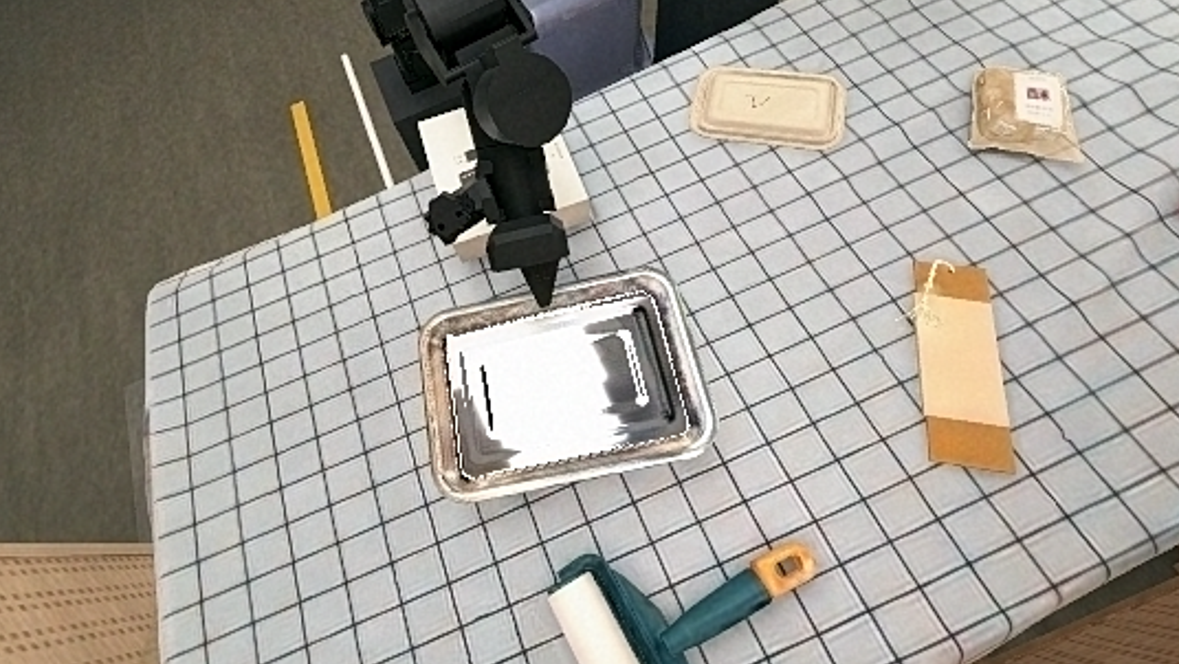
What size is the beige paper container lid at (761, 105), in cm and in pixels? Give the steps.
Real span ≈ 18.2 cm
Edge pixels: (693, 98), (844, 115)
Apparent span = √((844 - 693)² + (115 - 98)²) = 152 px
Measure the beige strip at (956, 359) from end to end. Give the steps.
Real span ≈ 21.1 cm
Edge pixels: (943, 261), (972, 468)
Apparent span = √((972 - 943)² + (468 - 261)²) = 209 px
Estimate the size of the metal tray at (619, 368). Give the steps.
Real span ≈ 25.5 cm
Edge pixels: (424, 411), (699, 355)
Apparent span = √((699 - 424)² + (411 - 355)²) = 281 px
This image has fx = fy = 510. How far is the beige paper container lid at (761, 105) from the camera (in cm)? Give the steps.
Distance = focal length × real span / apparent span = 510 × 18.2 / 152 = 61.1 cm
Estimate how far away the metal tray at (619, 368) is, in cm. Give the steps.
Distance = focal length × real span / apparent span = 510 × 25.5 / 281 = 46.3 cm
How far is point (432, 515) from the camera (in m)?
0.509
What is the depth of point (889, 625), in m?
0.424
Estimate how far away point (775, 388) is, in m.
0.512
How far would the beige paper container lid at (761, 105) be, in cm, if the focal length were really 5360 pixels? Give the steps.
Distance = focal length × real span / apparent span = 5360 × 18.2 / 152 = 641.8 cm
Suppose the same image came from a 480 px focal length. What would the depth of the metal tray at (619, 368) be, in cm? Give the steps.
Distance = focal length × real span / apparent span = 480 × 25.5 / 281 = 43.6 cm
